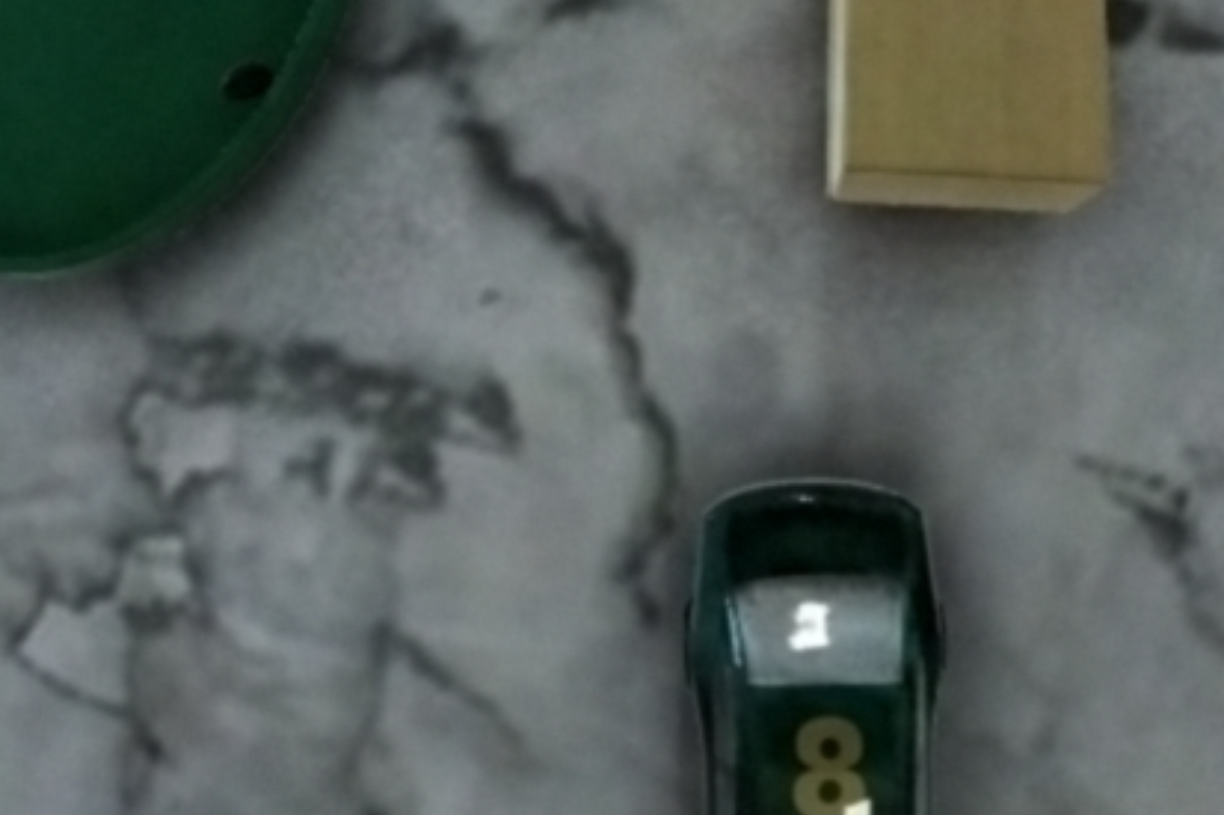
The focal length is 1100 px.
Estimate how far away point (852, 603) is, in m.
0.109
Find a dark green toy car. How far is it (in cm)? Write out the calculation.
Pixel: (792, 668)
Opposite edges: (703, 773), (933, 773)
Size in pixels = 933 - 703 = 230 px
Real size ≈ 2.4 cm
Distance = focal length × real size / size in pixels = 1100 × 2.4 / 230 = 11.5 cm
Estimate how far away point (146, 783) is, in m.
0.123
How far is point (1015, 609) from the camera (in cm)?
12.5
